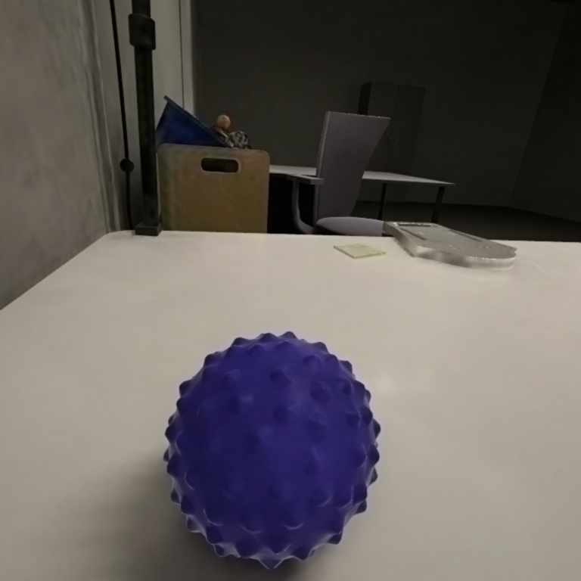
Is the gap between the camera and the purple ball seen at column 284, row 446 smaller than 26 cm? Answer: yes
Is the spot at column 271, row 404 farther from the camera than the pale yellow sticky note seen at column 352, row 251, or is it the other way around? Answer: pale yellow sticky note seen at column 352, row 251
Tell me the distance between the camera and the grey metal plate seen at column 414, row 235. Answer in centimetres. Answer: 65.9
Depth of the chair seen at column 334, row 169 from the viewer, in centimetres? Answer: 185.9
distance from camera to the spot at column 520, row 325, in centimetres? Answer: 36.4
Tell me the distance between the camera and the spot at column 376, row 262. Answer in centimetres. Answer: 54.0
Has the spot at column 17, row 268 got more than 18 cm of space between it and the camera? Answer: yes
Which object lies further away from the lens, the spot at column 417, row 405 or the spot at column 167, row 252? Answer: spot at column 167, row 252
